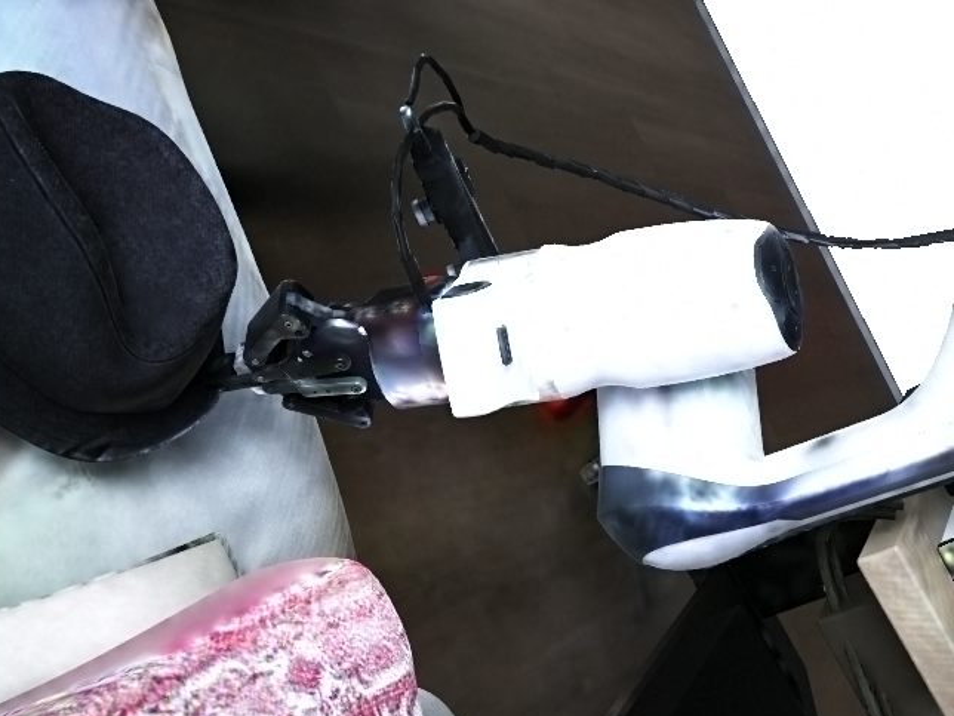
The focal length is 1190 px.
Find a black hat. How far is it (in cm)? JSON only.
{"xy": [91, 307], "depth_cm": 63.7}
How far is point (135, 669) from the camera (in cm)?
52.4
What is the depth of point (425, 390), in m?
0.686
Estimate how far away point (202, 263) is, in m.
0.689
